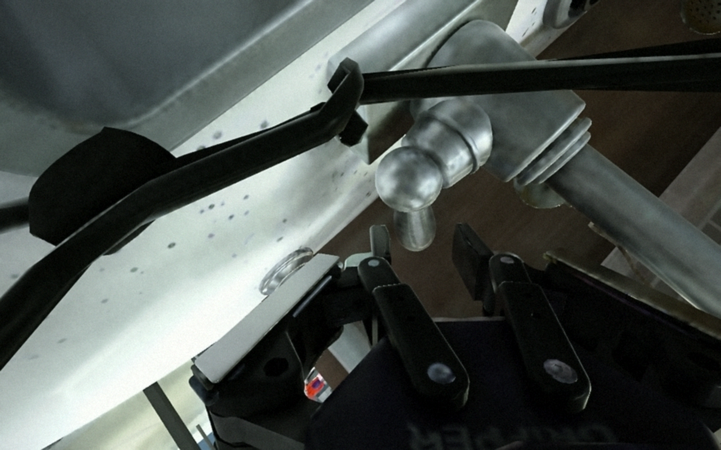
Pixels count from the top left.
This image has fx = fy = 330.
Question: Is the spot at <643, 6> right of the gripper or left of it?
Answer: right

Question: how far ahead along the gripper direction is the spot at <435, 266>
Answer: 6.1 cm

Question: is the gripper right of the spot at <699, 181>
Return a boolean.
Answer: false

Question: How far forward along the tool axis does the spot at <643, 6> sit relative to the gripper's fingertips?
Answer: 21.8 cm

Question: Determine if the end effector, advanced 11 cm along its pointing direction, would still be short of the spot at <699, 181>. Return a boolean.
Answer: false

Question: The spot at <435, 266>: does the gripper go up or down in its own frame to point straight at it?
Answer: down

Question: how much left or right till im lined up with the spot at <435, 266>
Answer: right 2.6 cm

